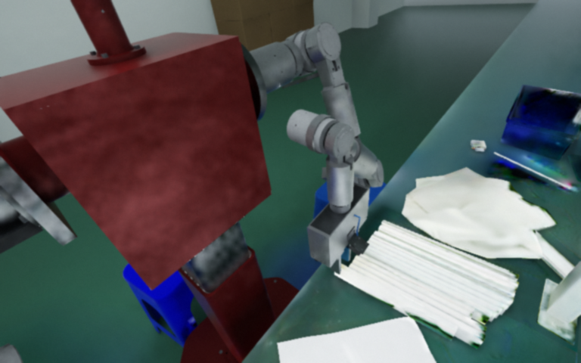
What's the camera depth reading for the long white strip located at [495, 280]? 528 mm
From the camera's point of view, is the blue bin located at [560, 121] more than 510 mm away? yes
Tell me the distance between the camera and the long white bar located at [477, 338]. 460 mm
Give the 3D distance separating the long white bar located at [477, 338] and the blue bin located at [560, 121]. 942 mm
Estimate the real-world distance between the long rectangular housing located at [420, 313] and the long white strip located at [495, 280]. 169 mm
